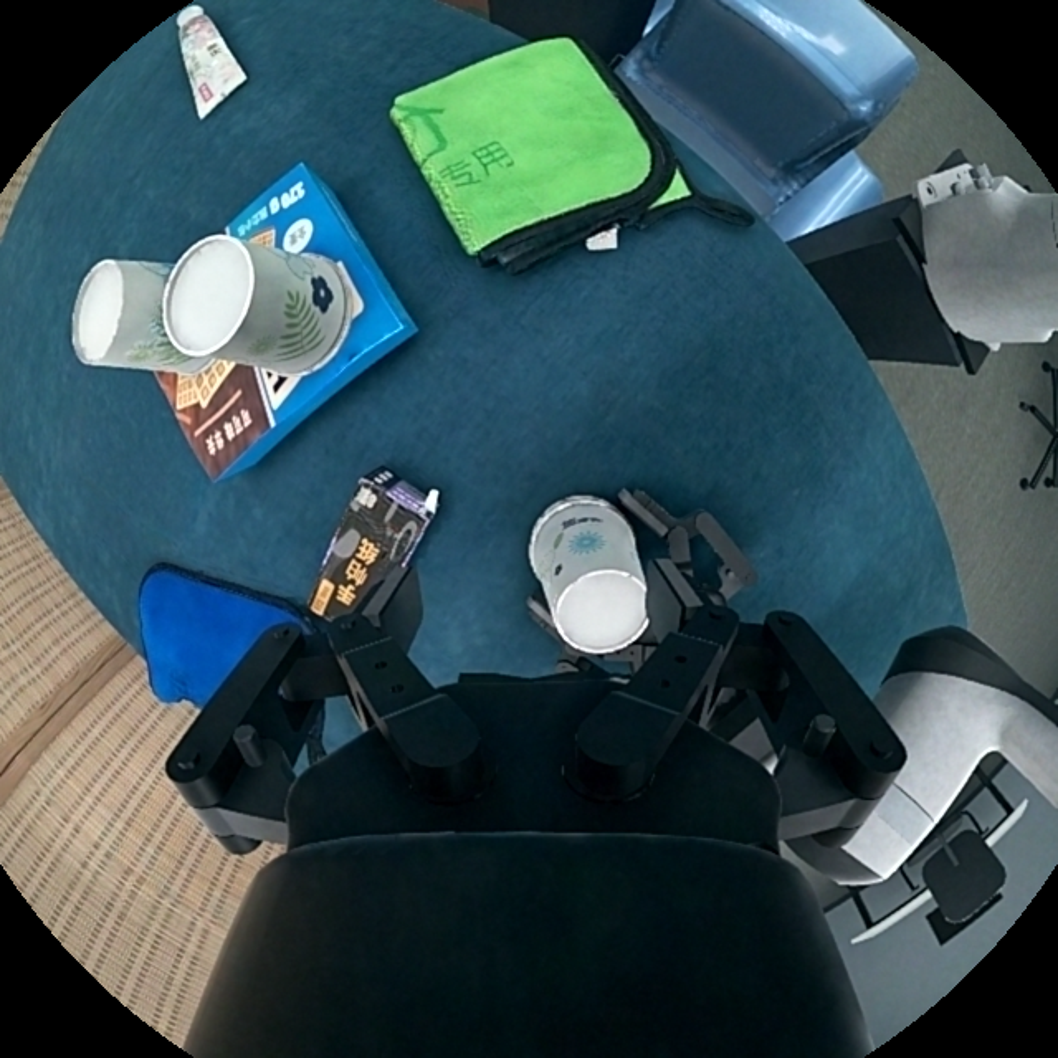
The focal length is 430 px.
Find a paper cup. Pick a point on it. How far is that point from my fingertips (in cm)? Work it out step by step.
Where the fingertips would meet: pixel (533, 583), depth ≈ 15.4 cm
Paper cup: pixel (600, 556), depth ≈ 21.2 cm
Ahead = object depth − fingertip depth = 21.2 − 15.4 = 5.8 cm
Right of the fingertips ≈ 3.4 cm
Down from the fingertips ≈ -0.6 cm
Straight-line distance = √(ahead² + right² + down²) = √(5.8² + 3.4² + (-0.6)²) = 6.7 cm
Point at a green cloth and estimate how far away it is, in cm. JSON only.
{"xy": [541, 118], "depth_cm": 17.5}
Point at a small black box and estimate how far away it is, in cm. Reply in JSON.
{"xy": [381, 536], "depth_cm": 25.7}
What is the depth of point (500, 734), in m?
0.07
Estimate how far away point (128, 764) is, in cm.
41.2
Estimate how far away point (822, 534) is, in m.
0.30
